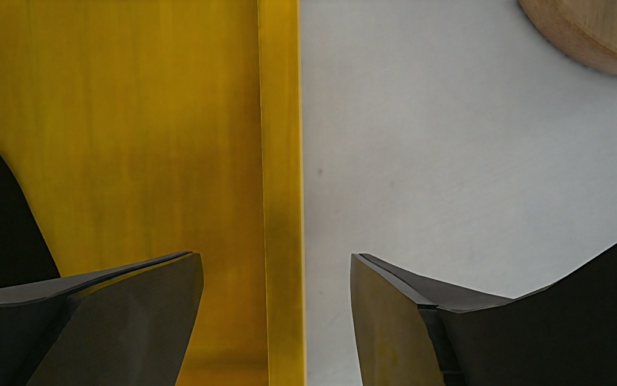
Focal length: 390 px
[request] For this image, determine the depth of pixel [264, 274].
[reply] 19.8 cm from the camera.
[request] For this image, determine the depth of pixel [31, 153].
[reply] 19.1 cm from the camera.
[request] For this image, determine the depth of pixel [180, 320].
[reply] 10.4 cm from the camera.
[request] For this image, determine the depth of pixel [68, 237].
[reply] 19.5 cm from the camera.
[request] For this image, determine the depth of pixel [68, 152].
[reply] 19.1 cm from the camera.
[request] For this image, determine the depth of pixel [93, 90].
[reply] 18.8 cm from the camera.
